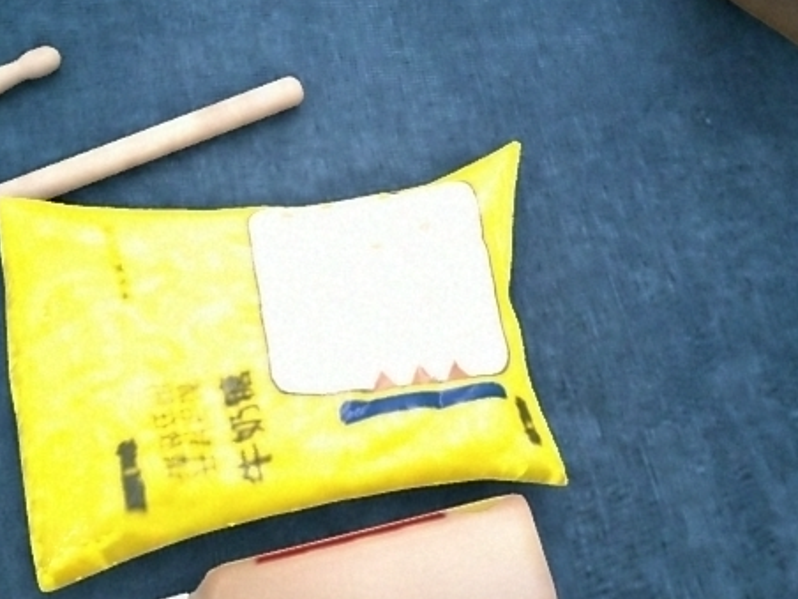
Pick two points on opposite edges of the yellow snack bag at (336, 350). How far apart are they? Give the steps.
Physical size: about 22.5 cm
Opposite edges: (12, 395), (518, 325)
Size in the image = sqrt((518 - 12)^2 + (395 - 325)^2) = 511 px
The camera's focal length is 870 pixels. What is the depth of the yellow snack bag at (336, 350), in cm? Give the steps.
Distance = focal length * physical size / size in the image = 870 * 22.5 / 511 = 38.3 cm
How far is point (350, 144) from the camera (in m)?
0.465
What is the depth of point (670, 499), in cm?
44.5
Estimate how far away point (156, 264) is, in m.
0.397
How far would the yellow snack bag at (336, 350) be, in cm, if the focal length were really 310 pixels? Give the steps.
Distance = focal length * physical size / size in the image = 310 * 22.5 / 511 = 13.6 cm
